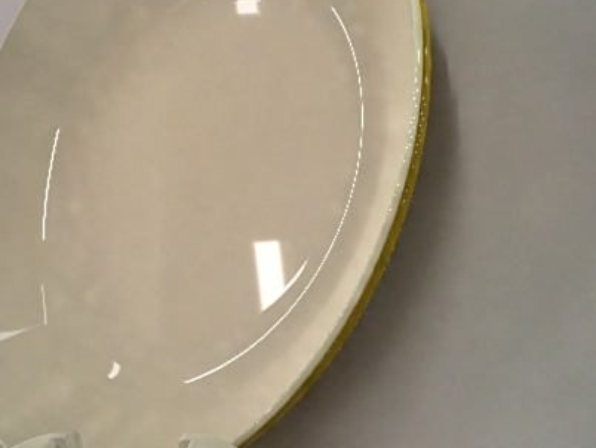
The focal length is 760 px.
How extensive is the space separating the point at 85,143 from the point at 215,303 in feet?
0.330

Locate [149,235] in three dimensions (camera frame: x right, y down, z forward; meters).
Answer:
(-0.050, 0.004, 0.254)

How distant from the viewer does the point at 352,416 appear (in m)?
0.202

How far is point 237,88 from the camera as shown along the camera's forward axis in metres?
0.244

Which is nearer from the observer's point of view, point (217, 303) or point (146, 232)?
point (217, 303)

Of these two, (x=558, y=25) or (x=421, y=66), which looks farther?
(x=558, y=25)

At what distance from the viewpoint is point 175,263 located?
0.243 metres

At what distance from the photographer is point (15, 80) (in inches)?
11.37

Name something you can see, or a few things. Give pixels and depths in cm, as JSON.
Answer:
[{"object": "cream plate", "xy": [162, 138], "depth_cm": 26.2}]

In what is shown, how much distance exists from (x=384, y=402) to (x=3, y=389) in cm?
12.7

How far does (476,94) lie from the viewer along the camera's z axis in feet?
0.657

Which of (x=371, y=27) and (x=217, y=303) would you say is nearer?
(x=371, y=27)

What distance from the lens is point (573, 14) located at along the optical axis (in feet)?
0.621

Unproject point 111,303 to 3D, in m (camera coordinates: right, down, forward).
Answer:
(-0.064, 0.027, 0.258)

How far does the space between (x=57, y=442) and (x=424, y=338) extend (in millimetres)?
96

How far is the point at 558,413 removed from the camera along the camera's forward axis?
0.564ft

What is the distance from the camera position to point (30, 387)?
9.62 inches

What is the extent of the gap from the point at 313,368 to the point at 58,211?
0.159 metres
